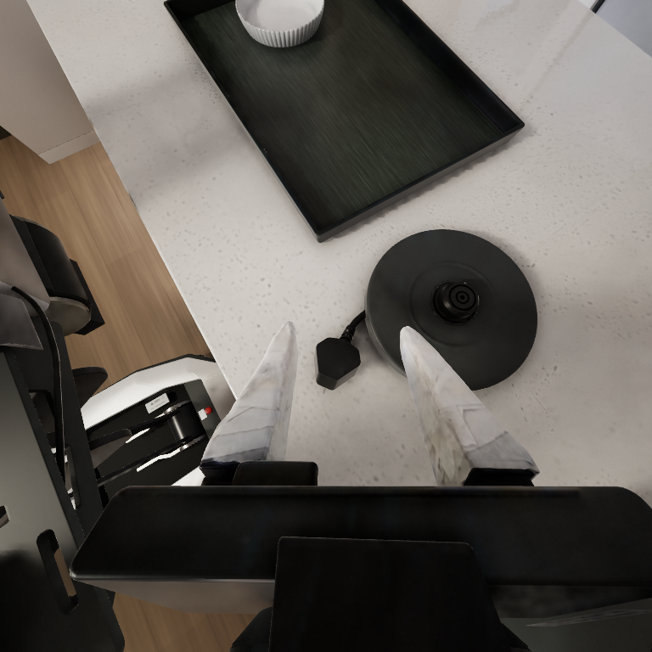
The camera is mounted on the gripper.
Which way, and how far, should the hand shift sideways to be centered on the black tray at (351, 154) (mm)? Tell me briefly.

11 millimeters right, more or less.

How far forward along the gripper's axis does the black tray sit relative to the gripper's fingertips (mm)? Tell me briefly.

195 millimeters ahead.

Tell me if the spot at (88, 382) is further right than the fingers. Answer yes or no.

no

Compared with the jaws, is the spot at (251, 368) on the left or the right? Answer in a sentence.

That's left.

